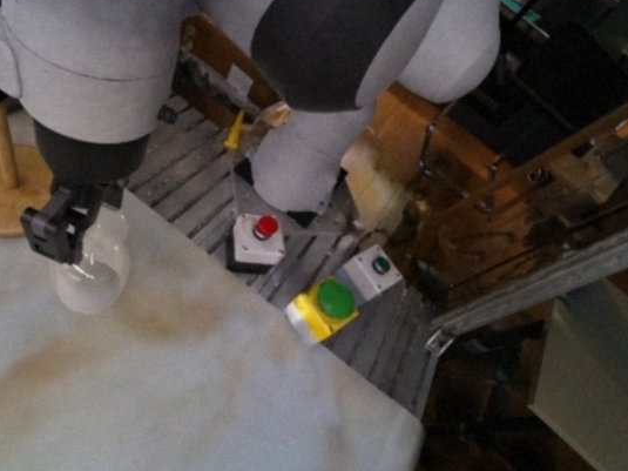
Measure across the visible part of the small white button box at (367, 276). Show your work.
Real size ≈ 6.8 cm
Endpoints: (353, 256), (379, 292)
Apparent size = sqrt((379 - 353)^2 + (292 - 256)^2) = 44 px
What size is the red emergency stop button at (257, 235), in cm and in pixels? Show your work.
Real size ≈ 9.6 cm
Endpoints: (257, 215), (257, 274)
Apparent size = 274 - 215 = 59 px
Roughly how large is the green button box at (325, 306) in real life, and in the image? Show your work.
Real size ≈ 10.3 cm
Endpoints: (295, 327), (350, 291)
Apparent size = sqrt((350 - 295)^2 + (327 - 291)^2) = 66 px
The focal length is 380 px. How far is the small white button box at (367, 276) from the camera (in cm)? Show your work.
Distance from the camera = focal length * real size / apparent size = 380 * 6.8 / 44 = 58.7 cm
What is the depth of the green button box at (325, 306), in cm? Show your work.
Distance from the camera = focal length * real size / apparent size = 380 * 10.3 / 66 = 59.3 cm
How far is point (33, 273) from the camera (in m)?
0.483
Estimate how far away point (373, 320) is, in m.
0.651
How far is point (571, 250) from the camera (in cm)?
107.7
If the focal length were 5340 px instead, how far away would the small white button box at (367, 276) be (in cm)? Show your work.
Distance from the camera = focal length * real size / apparent size = 5340 * 6.8 / 44 = 825.3 cm
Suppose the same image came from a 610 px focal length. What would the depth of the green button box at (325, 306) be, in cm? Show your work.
Distance from the camera = focal length * real size / apparent size = 610 * 10.3 / 66 = 95.2 cm
